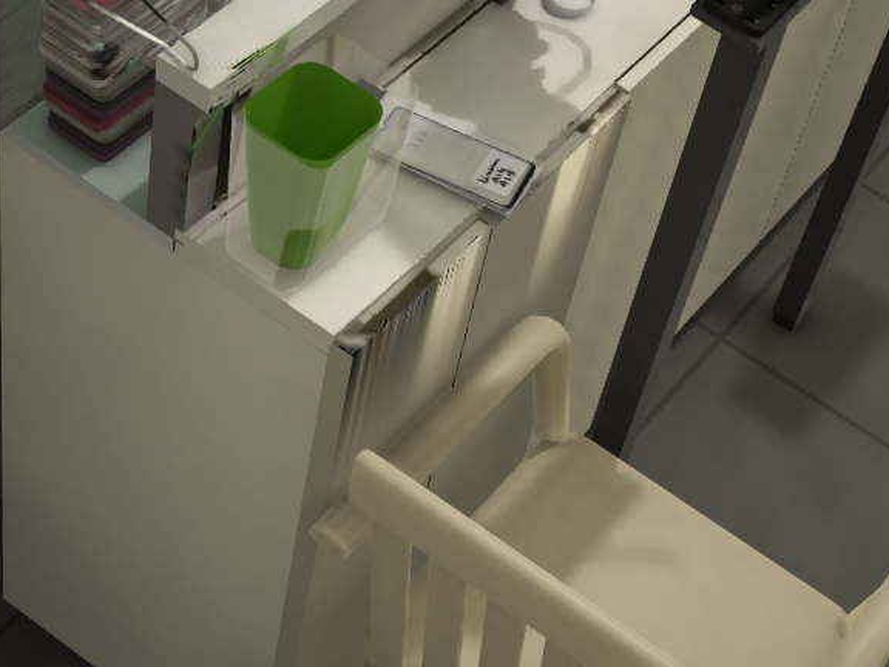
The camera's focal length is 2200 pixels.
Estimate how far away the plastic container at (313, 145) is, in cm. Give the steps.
Actual size ≈ 24.5 cm
Edges: (276, 288), (342, 37)
Size in the image = √((342 − 276)² + (288 − 37)²) = 260 px
Distance from the camera = focal length × actual size ÷ size in the image = 2200 × 24.5 ÷ 260 = 207.3 cm
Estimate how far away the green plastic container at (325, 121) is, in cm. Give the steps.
Actual size ≈ 10.4 cm
Edges: (268, 83), (359, 143)
Size in the image = √((359 − 268)² + (143 − 83)²) = 109 px
Distance from the camera = focal length × actual size ÷ size in the image = 2200 × 10.4 ÷ 109 = 209.9 cm
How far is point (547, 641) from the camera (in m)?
2.042
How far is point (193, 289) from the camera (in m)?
2.158
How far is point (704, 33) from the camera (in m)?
2.509
